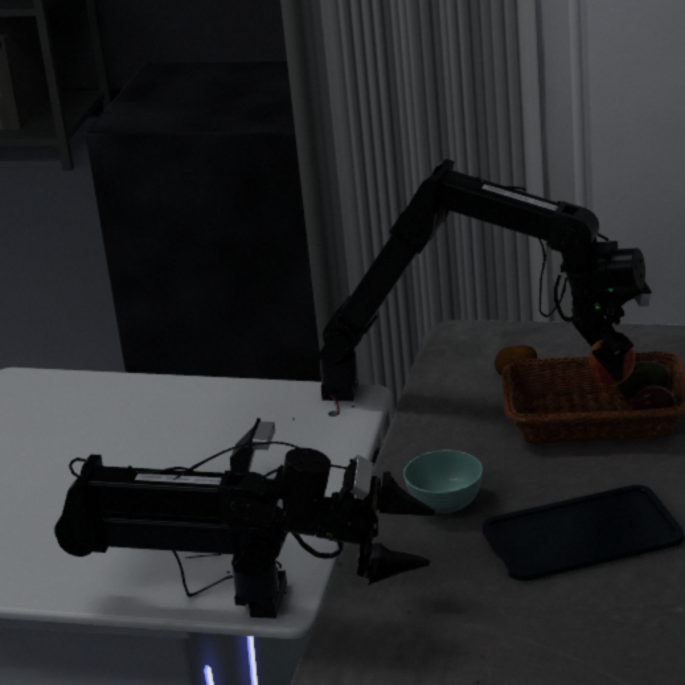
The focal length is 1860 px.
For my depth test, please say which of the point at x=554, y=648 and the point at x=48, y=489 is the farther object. the point at x=48, y=489
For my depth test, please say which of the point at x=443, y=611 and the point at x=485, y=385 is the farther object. the point at x=485, y=385
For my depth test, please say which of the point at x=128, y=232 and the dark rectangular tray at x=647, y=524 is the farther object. the point at x=128, y=232
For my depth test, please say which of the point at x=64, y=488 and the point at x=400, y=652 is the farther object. the point at x=64, y=488
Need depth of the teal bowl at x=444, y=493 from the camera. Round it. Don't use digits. two hundred seventy-seven centimetres
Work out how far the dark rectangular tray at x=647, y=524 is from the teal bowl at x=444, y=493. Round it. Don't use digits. thirty centimetres
